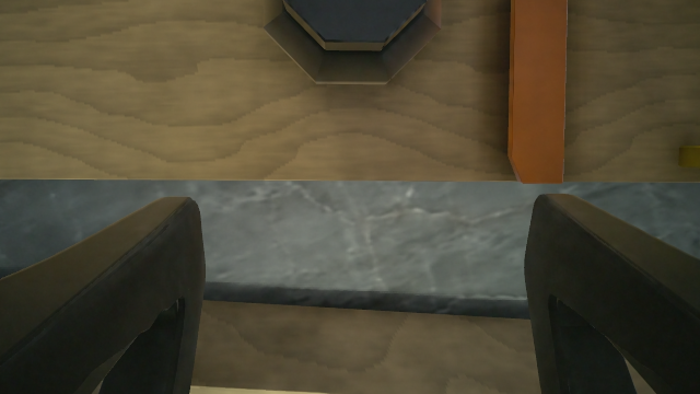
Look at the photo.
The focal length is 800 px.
Operator: Check whether the surface at (524, 393) lies at a greater depth than the surface at (346, 71).
Robot: yes
Operator: Need to know if the surface at (435, 238) is further from the camera than the surface at (94, 117).
Robot: yes
Operator: Find the depth of the surface at (594, 118). A rough figure will do.
Robot: ~15 cm
